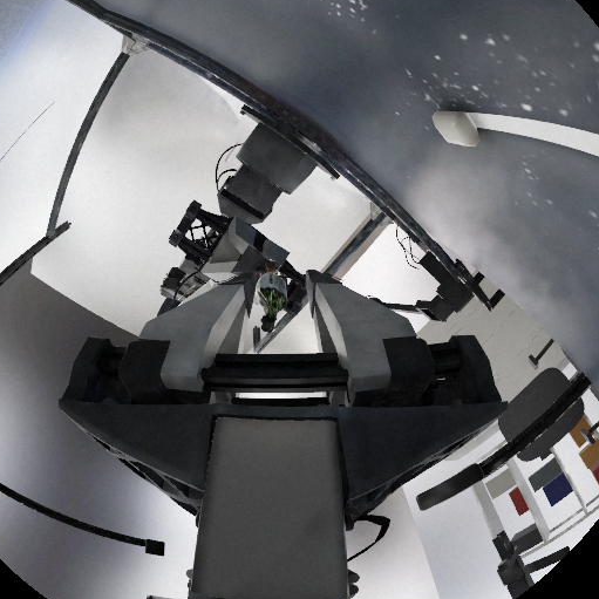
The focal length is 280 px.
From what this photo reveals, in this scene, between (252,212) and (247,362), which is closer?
(247,362)

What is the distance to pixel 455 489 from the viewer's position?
250mm

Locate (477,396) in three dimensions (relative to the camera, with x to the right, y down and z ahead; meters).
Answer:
(0.058, 0.033, 0.074)

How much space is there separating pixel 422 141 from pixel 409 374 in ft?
0.495

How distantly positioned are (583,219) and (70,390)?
0.665 ft

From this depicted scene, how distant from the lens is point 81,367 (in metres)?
0.074

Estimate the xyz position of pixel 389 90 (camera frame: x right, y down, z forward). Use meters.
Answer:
(0.051, -0.109, 0.113)

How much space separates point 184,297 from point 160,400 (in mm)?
538

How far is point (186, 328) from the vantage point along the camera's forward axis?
0.267 feet

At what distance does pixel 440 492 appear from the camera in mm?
260

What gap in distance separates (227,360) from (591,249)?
6.27 inches

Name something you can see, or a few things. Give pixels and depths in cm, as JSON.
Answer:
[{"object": "candy", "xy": [277, 299], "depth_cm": 15.9}]

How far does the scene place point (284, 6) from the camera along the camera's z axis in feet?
0.258

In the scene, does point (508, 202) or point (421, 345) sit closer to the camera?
point (421, 345)

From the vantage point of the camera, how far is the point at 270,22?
10.3 centimetres

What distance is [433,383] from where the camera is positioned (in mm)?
110

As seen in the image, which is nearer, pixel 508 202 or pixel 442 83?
pixel 442 83

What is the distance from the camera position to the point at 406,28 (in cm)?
5.6
